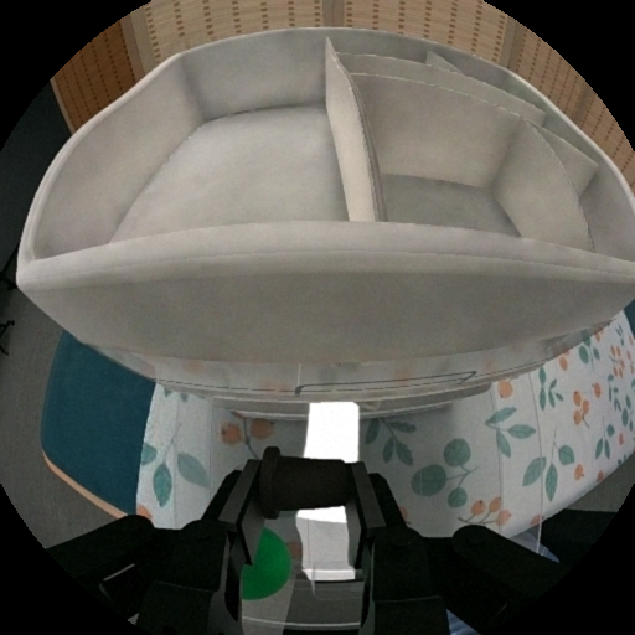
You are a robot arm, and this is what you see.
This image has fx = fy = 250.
Please report the distance between the lens and pixel [63, 428]. In mm, please. Number only. 190
Where along the depth axis is pixel [243, 161], counting from the camera? In mm, please. Number only. 80
Determine whether pixel [309, 187] or pixel [128, 512] is closer to the camera. pixel [309, 187]
So which is further, pixel [231, 304] or pixel [155, 390]? pixel [155, 390]
How far is pixel [264, 192] from me, looking through this camera? In mm, please. Number only. 69
